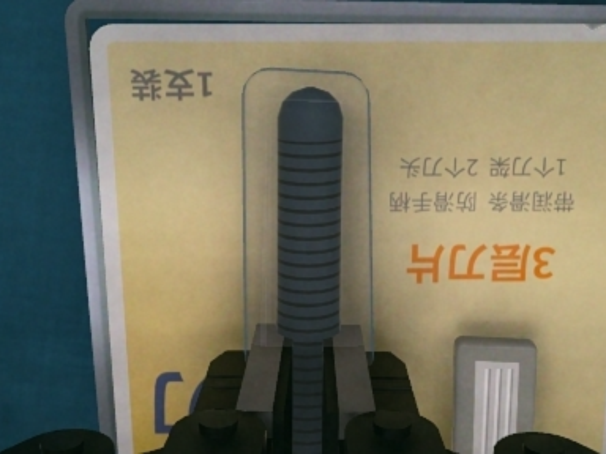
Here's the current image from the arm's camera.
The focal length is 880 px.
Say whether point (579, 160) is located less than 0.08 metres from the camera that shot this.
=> No.
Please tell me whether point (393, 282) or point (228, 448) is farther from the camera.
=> point (393, 282)
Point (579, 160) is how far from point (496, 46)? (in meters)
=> 0.024
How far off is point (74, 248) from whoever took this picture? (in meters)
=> 0.220
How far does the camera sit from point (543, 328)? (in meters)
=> 0.156
